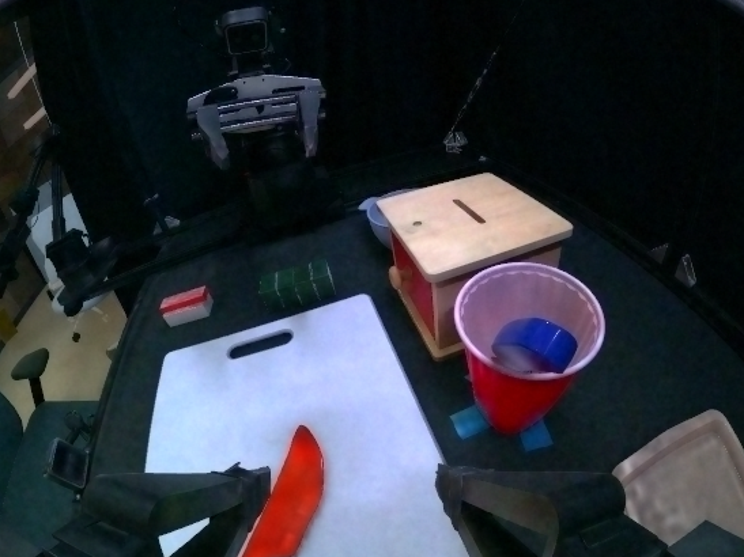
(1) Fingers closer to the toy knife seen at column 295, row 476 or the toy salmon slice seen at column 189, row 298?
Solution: The toy knife
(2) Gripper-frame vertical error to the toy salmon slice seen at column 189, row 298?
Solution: 73 millimeters up
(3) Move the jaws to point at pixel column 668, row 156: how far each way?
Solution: 368 millimeters right, then 229 millimeters up
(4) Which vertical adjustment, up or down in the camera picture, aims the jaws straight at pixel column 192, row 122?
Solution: Up
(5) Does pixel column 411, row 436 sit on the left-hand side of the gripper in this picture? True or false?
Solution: False
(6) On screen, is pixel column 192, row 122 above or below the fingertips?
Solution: Above
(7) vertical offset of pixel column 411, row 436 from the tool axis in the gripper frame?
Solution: 38 millimeters down
